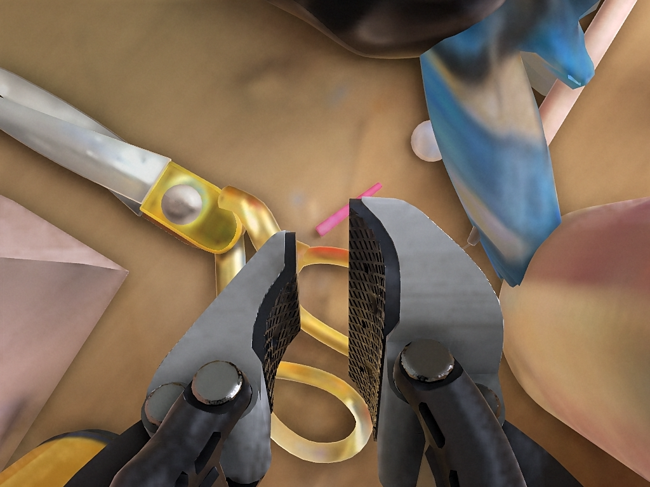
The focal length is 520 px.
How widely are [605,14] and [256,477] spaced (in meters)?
0.182

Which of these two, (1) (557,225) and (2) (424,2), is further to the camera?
(1) (557,225)

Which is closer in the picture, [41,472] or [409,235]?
[409,235]

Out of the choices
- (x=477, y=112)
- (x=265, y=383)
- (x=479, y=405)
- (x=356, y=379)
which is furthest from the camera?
(x=477, y=112)

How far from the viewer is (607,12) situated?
0.587 feet

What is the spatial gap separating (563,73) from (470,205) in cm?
5.1

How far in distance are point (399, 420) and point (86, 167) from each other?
5.68 inches

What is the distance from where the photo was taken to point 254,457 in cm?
9.7

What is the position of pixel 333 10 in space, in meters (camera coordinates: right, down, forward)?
(0.003, -0.073, 0.164)

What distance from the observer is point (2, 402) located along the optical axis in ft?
0.537

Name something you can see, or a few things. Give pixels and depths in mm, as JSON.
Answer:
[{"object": "blue striped strip", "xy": [546, 44], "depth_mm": 168}, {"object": "white button", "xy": [426, 134], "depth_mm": 185}, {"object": "pale pink rod", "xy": [614, 11], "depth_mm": 178}, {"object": "gold handled scissors", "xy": [88, 144], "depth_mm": 180}, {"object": "pink plastic stick", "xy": [336, 217], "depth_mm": 184}]

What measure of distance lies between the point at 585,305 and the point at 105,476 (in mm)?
108

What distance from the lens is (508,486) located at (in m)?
0.065

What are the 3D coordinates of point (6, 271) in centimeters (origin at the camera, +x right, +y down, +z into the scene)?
(-8.1, 0.7, 13.3)

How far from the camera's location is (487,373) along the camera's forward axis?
94 millimetres

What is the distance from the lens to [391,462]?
9.8 centimetres

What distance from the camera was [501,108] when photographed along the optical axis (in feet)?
0.547

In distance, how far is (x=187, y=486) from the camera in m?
0.070
